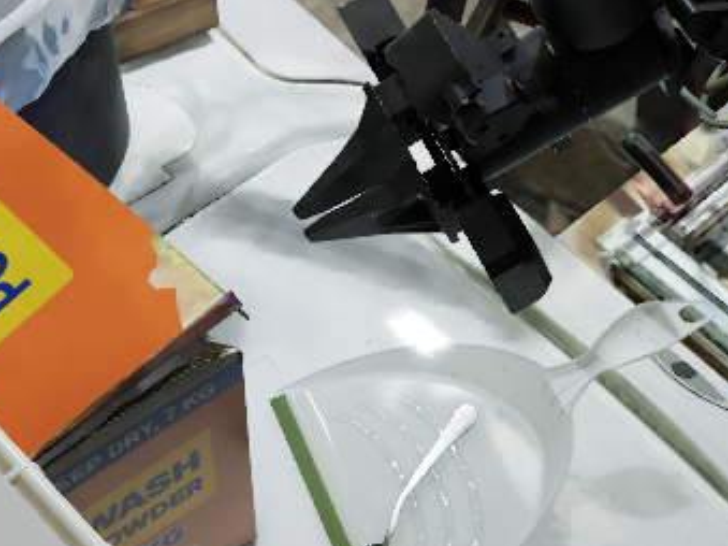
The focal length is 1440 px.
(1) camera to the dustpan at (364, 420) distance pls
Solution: The depth is 1070mm.
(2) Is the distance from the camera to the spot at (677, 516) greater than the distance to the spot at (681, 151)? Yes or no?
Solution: no
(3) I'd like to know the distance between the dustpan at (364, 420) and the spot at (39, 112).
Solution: About 327mm.
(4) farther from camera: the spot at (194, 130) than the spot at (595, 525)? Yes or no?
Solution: yes
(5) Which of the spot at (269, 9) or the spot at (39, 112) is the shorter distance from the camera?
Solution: The spot at (39, 112) is nearer.
